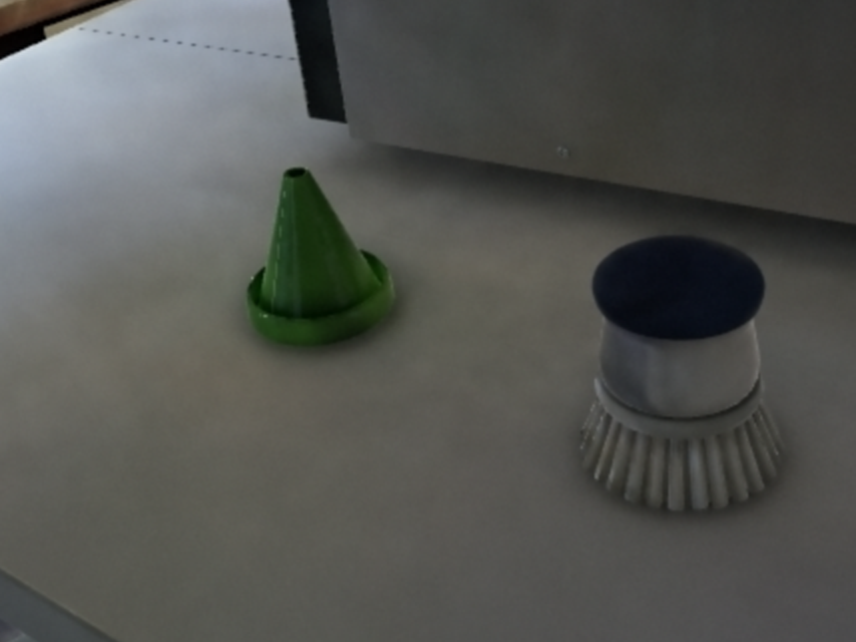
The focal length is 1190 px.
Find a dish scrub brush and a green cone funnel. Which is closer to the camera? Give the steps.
Dish scrub brush: pixel (651, 393), depth: about 39.7 cm
Green cone funnel: pixel (330, 282), depth: about 53.2 cm
Depths: 39.7 < 53.2
Closer to the camera: dish scrub brush
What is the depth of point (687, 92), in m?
0.529
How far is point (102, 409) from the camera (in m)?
0.515
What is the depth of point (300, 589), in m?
0.402
